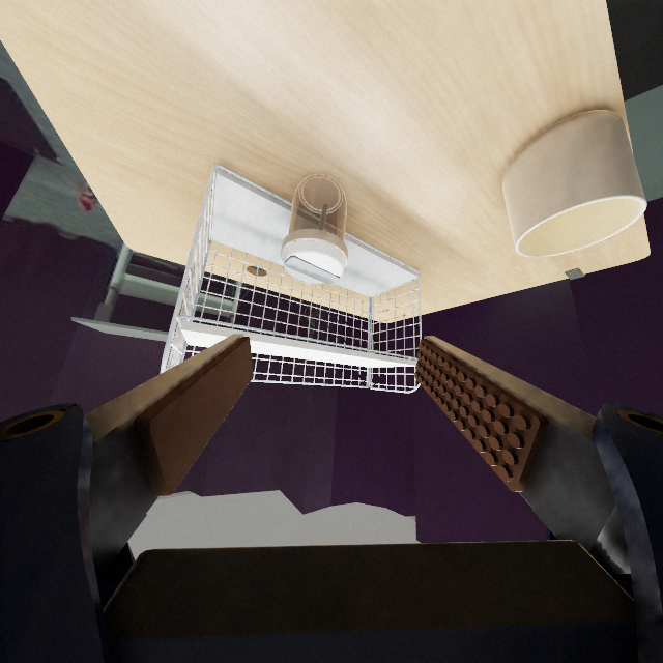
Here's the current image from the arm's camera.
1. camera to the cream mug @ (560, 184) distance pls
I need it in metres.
~0.171 metres.
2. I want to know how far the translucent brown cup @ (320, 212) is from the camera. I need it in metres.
~0.225 metres.
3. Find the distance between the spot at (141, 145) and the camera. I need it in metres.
~0.229 metres.
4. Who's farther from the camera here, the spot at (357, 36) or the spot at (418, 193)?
The spot at (418, 193).
